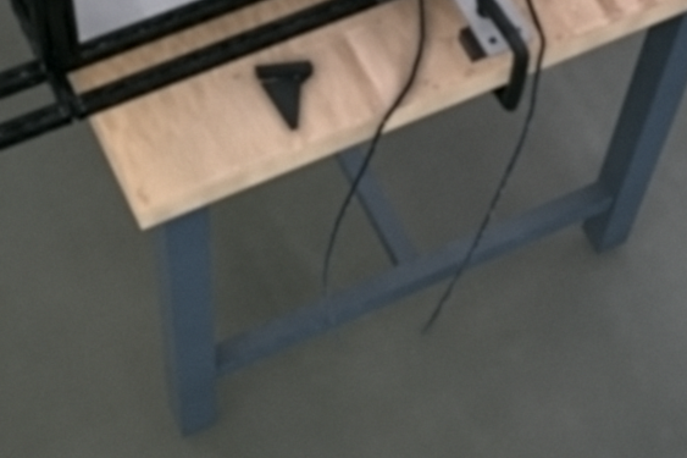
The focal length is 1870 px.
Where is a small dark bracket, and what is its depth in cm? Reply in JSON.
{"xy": [280, 93], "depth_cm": 189.4}
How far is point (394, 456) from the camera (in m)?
2.51
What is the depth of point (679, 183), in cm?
277.3
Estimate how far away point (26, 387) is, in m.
2.51
